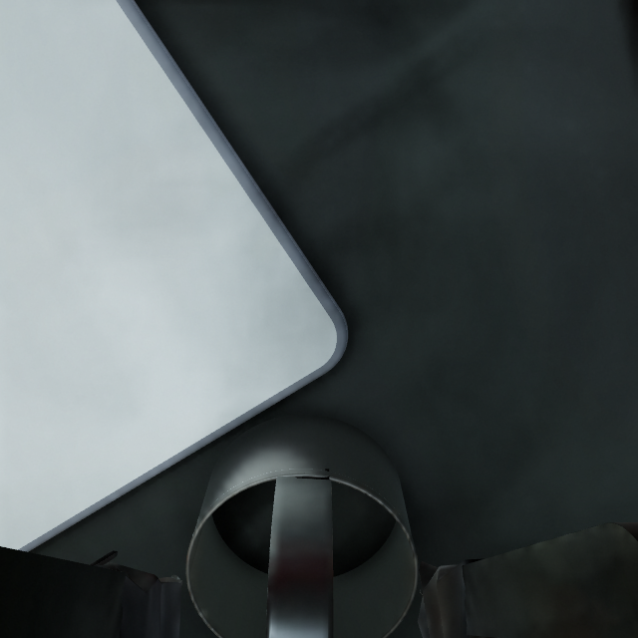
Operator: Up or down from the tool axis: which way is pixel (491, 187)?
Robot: up
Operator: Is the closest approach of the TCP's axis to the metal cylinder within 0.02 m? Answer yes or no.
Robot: Yes.
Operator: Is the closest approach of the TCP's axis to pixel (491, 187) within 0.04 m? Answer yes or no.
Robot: No.
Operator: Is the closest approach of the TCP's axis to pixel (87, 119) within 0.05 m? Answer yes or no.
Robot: No.
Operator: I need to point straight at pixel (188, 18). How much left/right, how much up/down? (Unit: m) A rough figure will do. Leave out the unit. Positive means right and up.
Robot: -0.03, +0.12
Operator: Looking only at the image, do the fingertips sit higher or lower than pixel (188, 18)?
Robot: Lower.
